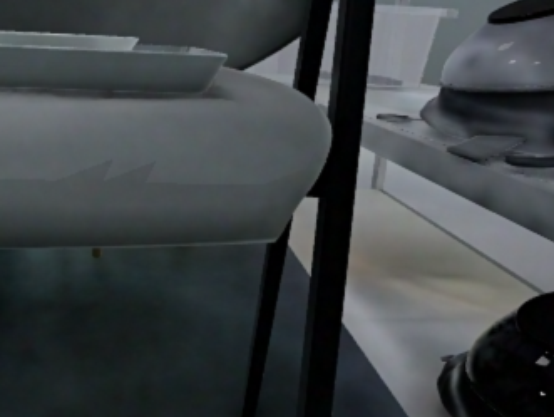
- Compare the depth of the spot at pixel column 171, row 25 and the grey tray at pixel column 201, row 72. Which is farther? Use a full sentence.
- Seen from the camera, of the spot at pixel column 171, row 25 and the grey tray at pixel column 201, row 72 the further one is the spot at pixel column 171, row 25.
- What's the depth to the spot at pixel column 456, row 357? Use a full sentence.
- Relative to the camera, the spot at pixel column 456, row 357 sits at a depth of 97.3cm.
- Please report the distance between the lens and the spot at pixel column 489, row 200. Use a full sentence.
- Measured from the camera, the spot at pixel column 489, row 200 is 63.1cm away.
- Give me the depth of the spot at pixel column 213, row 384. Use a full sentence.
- In this image, the depth of the spot at pixel column 213, row 384 is roughly 76.2cm.
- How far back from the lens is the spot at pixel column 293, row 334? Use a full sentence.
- From the lens, the spot at pixel column 293, row 334 is about 91.7cm away.
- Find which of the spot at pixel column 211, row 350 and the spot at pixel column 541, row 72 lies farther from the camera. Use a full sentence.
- Checking the spot at pixel column 211, row 350 against the spot at pixel column 541, row 72, the farther from the camera turns out to be the spot at pixel column 211, row 350.
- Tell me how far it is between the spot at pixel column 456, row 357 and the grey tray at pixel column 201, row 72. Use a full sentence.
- The real-world distance between the spot at pixel column 456, row 357 and the grey tray at pixel column 201, row 72 is approximately 83.8cm.
